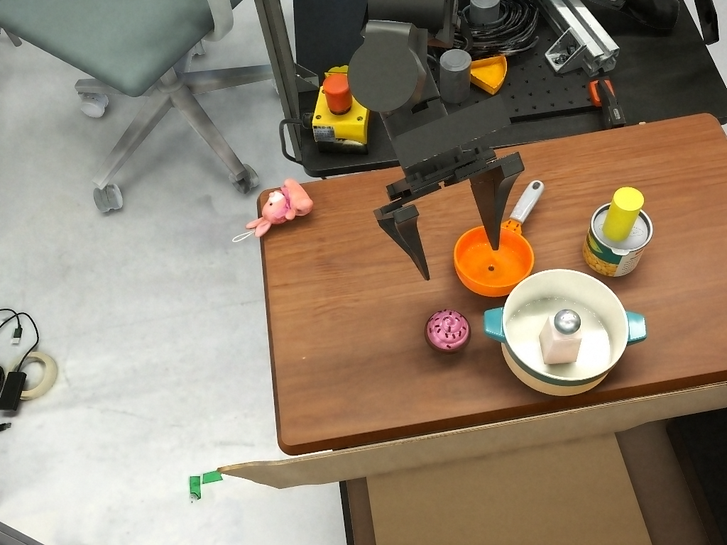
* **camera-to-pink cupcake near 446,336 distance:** 73.0 cm
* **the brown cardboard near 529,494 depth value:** 80.4 cm
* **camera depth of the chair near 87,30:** 150.0 cm
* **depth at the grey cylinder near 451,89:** 97.2 cm
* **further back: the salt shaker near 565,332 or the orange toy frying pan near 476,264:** The orange toy frying pan
